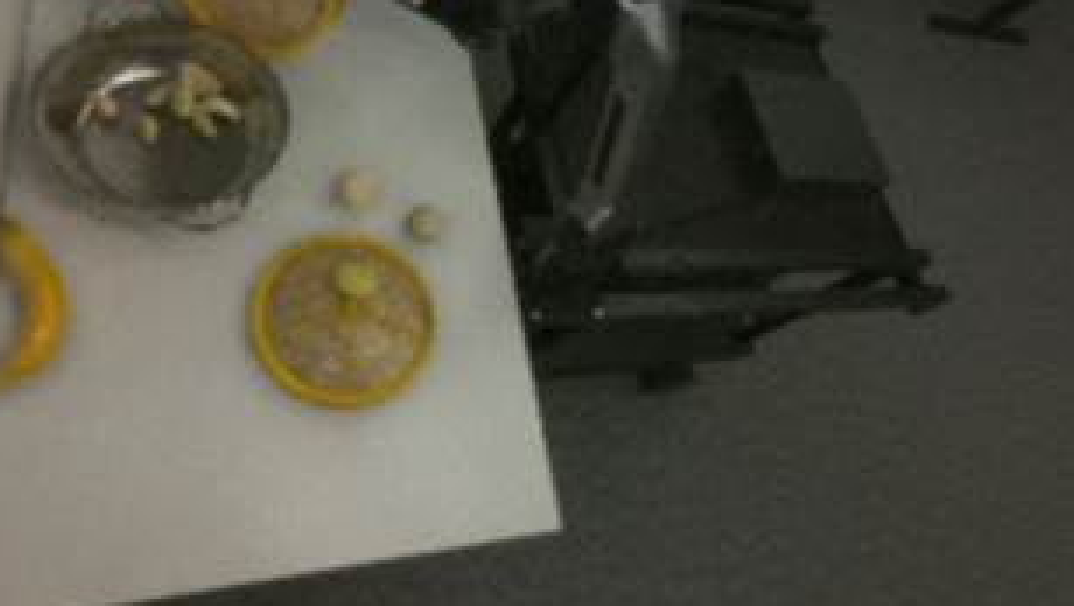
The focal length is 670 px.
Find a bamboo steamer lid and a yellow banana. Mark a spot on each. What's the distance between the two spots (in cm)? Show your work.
Bamboo steamer lid: at (302, 348), depth ≈ 76.0 cm
Yellow banana: at (43, 341), depth ≈ 67.1 cm
Difference in the image plane ≈ 23.7 cm
Depth difference = 76.0 - 67.1 = 8.9 cm
Total distance = √(difference in the image plane² + depth difference²) = √(23.7² + 8.9²) = 25.3 cm
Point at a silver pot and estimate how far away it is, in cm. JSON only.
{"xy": [110, 173], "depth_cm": 80.1}
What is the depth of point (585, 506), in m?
1.602
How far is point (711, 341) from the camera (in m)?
1.617
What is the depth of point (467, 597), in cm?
143.1
